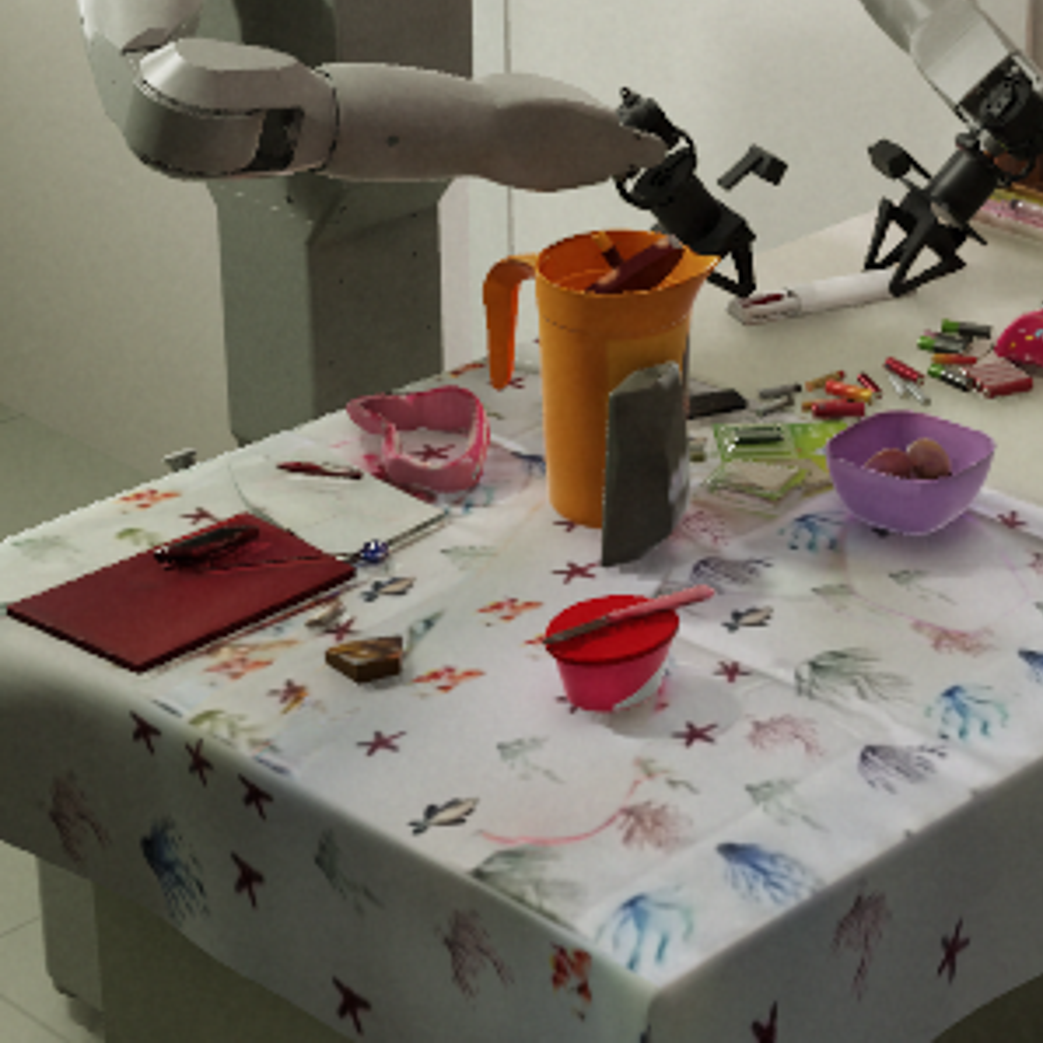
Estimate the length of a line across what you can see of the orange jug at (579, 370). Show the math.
Actual span ≈ 24.6 cm
Edge pixels: (550, 507), (611, 227)
Apparent span = √((611 − 550)² + (507 − 227)²) = 287 px
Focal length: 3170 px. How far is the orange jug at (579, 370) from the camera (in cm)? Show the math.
Depth = focal length × actual span ÷ apparent span = 3170 × 24.6 ÷ 287 = 271.7 cm
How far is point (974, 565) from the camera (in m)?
2.673
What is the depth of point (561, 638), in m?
2.406
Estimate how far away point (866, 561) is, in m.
2.672
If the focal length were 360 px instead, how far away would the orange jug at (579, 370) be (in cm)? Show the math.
Depth = focal length × actual span ÷ apparent span = 360 × 24.6 ÷ 287 = 30.9 cm
